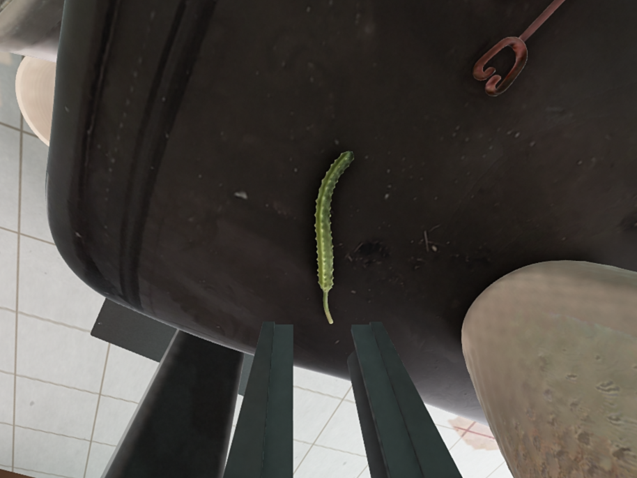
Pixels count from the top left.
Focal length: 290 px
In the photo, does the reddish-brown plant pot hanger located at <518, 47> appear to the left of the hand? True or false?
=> False
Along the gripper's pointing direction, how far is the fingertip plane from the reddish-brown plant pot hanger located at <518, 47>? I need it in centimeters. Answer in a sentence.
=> To be level with the reddish-brown plant pot hanger located at <518, 47>, the gripper must still advance 7.8 cm.
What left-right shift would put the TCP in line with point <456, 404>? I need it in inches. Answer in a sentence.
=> To be in line with point <456, 404>, the fingertips should slide 5.8 in to the right.
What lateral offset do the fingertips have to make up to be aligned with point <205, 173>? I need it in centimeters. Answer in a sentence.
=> Centering the tool tip on point <205, 173> calls for a sideways translation of 6.1 cm to the left.
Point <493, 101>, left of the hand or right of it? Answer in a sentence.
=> Relative to my fingers, point <493, 101> is on my right.
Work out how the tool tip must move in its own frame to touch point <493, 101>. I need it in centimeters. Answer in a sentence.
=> Measured from the fingertips in the gripper frame, point <493, 101> lies 9.9 cm to the right, 9.1 cm up and 9.0 cm forward.
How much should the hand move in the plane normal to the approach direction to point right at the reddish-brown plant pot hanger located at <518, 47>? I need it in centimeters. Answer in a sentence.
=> To center the reddish-brown plant pot hanger located at <518, 47> on the tool axis, the gripper moves 9.7 cm to the right and 11.4 cm up.
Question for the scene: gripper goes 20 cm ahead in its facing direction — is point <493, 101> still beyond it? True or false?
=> False
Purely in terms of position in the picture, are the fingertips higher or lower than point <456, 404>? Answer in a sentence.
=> In the picture, the fingertips appear higher than point <456, 404>.
